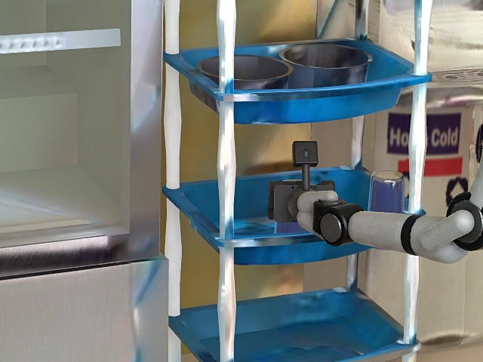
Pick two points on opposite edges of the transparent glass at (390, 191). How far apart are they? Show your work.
Physical size ~ 6.4 cm
Opposite edges: (369, 190), (405, 192)
Size in the image = sqrt((405 - 369)**2 + (192 - 190)**2) = 36 px
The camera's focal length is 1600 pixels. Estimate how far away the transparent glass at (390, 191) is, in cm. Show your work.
Distance from the camera = focal length * physical size / size in the image = 1600 * 6.4 / 36 = 284.4 cm
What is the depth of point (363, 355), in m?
2.94
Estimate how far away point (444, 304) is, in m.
3.24
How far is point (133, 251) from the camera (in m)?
2.88
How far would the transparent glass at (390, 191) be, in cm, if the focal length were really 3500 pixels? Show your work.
Distance from the camera = focal length * physical size / size in the image = 3500 * 6.4 / 36 = 622.2 cm
